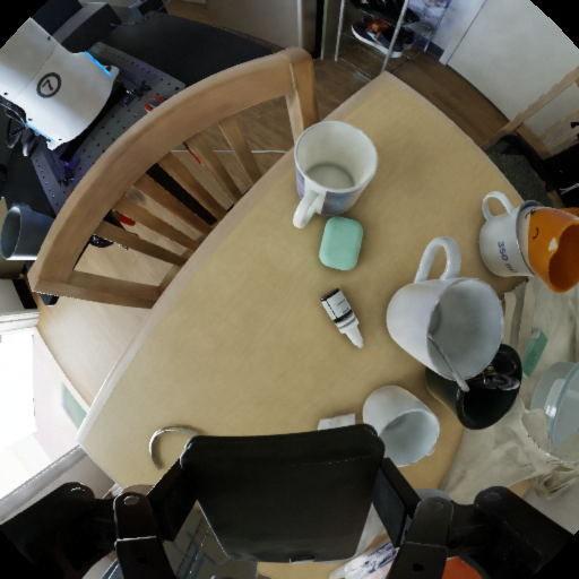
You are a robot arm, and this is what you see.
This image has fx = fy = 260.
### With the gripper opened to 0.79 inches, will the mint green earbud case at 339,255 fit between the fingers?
No.

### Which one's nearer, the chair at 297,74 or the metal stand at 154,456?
chair

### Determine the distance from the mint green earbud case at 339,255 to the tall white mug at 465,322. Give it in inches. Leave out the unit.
6.4

